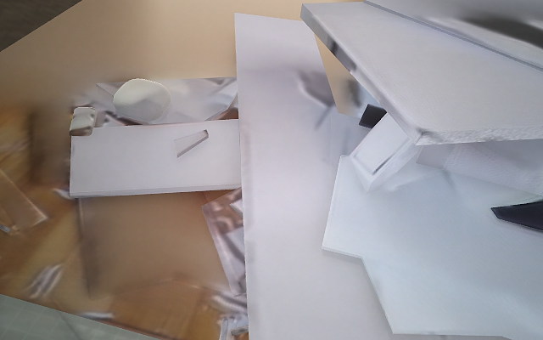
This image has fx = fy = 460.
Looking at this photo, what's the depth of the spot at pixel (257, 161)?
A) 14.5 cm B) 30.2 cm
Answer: B) 30.2 cm
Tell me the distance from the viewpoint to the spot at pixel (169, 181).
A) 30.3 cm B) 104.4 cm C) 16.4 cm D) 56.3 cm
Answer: A) 30.3 cm
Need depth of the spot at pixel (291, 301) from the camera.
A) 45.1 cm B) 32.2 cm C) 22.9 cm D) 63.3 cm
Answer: C) 22.9 cm
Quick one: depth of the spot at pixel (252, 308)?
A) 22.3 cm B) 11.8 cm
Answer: A) 22.3 cm
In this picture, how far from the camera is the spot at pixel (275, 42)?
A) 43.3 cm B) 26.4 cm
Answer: A) 43.3 cm
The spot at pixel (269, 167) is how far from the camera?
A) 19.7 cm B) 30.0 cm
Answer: B) 30.0 cm
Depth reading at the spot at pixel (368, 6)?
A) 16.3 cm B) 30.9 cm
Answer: B) 30.9 cm
